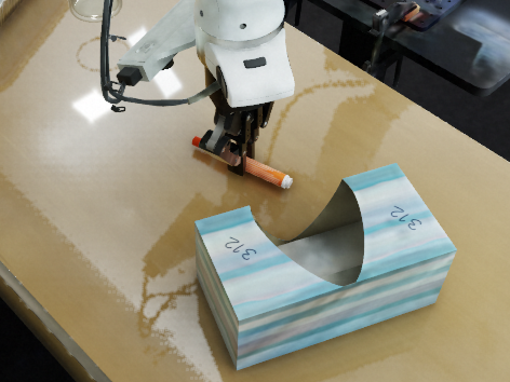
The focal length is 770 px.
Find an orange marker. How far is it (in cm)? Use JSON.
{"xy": [265, 174], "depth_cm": 89.6}
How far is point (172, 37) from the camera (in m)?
0.786
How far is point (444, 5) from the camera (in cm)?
123.4
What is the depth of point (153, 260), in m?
0.838
